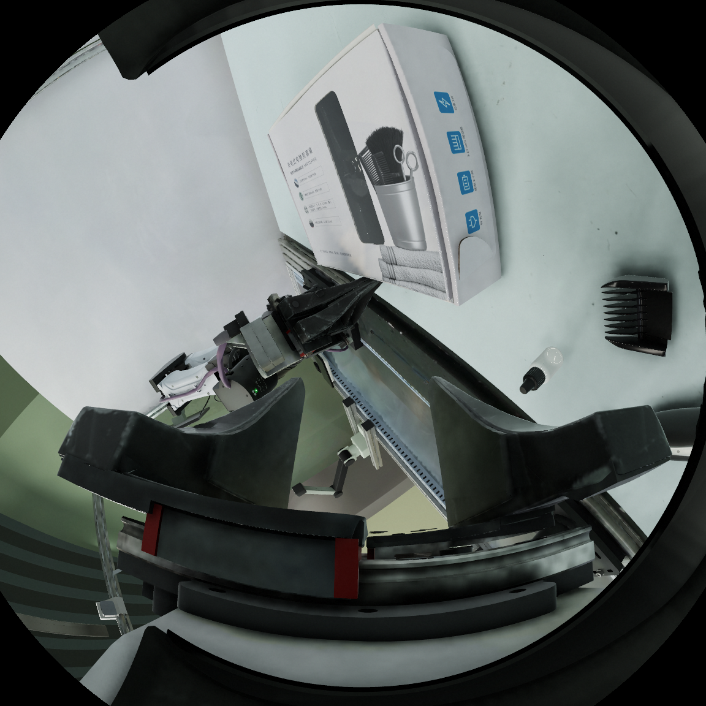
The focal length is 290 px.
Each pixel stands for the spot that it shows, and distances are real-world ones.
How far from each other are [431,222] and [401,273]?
73mm

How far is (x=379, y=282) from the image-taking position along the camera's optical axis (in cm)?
33.3

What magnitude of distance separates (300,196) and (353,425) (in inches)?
31.49

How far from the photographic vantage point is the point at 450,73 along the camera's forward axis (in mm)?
123

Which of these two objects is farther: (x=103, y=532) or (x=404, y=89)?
(x=103, y=532)

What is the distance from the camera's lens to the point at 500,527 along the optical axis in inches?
2.61

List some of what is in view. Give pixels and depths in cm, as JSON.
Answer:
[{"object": "small oil bottle", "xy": [552, 360], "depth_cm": 19.5}, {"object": "white cardboard box", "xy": [424, 225], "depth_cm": 19.0}, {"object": "black guide comb", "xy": [652, 334], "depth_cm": 11.3}]

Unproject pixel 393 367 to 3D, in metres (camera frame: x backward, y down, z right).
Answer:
(-0.552, 0.028, 0.078)

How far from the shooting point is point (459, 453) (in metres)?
0.10

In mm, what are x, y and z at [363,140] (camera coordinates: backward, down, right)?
(-181, -164, 8)

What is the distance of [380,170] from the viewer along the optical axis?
0.622ft

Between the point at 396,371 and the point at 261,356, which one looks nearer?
the point at 261,356

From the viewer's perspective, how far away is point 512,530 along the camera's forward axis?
6.5 centimetres

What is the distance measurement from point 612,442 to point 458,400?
77mm

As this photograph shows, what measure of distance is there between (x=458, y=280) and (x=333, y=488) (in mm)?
1054

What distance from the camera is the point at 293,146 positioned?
0.27 m

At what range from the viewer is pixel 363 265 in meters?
0.30

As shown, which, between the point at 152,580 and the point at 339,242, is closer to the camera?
the point at 152,580
